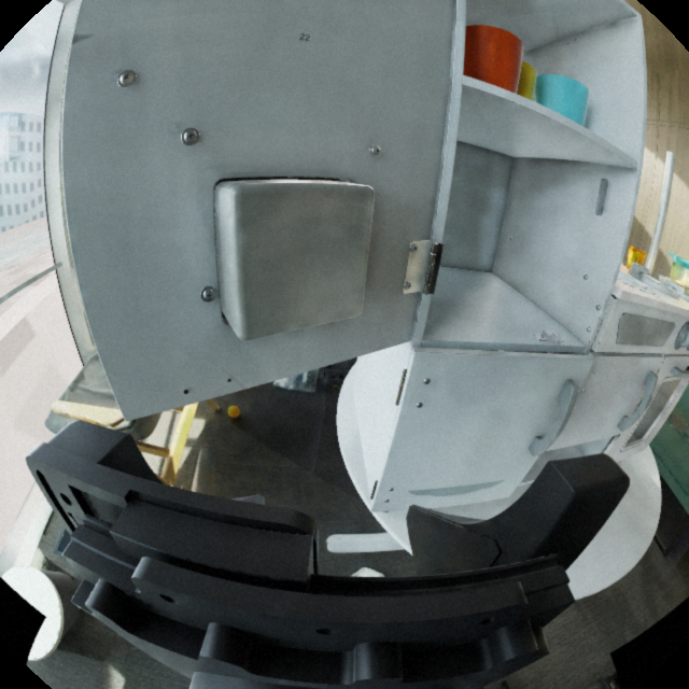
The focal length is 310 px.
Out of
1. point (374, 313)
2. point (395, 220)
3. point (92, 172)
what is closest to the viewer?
point (92, 172)

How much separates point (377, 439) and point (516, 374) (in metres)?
0.208

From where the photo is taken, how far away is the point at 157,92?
0.096 m

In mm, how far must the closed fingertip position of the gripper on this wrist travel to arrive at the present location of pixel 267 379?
109

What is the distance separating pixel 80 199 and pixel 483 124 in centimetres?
38.9

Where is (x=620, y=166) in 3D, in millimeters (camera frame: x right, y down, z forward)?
(325, -210, 220)

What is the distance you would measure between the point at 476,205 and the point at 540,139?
0.724 ft

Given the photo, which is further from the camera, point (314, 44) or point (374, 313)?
point (374, 313)

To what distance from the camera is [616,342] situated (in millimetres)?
303

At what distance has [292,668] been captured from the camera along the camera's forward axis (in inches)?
1.01

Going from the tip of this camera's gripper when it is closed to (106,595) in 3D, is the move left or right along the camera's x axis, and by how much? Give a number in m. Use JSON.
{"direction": "left", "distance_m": 0.030}

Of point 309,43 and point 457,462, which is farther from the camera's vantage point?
point 457,462

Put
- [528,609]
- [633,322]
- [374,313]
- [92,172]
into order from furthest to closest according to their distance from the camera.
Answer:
[633,322] > [374,313] > [92,172] > [528,609]

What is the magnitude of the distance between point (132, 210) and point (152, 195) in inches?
0.49

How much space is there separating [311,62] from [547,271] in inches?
16.53

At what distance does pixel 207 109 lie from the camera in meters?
0.115

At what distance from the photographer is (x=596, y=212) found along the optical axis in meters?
0.281

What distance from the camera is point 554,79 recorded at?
20.8 cm

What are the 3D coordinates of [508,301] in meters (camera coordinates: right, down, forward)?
(0.242, -0.063, 0.413)

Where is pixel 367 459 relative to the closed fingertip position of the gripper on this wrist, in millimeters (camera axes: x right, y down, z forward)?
(42, 100, 333)

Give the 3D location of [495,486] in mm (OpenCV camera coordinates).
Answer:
(241, 226, 421)

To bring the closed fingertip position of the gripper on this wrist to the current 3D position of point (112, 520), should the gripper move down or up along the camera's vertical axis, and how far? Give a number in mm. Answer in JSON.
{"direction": "up", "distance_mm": 52}

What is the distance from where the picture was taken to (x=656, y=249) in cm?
49.0

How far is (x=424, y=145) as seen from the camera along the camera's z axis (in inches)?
7.59

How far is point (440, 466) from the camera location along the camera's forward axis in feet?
1.233

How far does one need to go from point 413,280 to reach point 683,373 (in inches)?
23.47

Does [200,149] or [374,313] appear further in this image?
[374,313]
